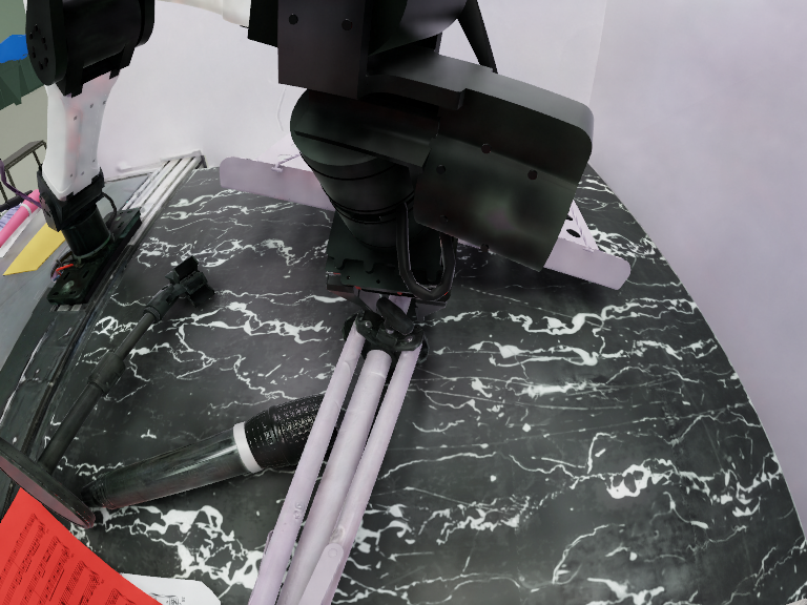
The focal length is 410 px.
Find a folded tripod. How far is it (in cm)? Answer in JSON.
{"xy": [368, 335], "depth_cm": 29.5}
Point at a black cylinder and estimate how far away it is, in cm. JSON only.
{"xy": [283, 447], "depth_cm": 25.1}
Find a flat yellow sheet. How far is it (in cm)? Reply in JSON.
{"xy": [42, 242], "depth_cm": 50.9}
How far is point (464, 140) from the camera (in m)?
0.14
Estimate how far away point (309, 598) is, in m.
0.16
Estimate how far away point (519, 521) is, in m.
0.25
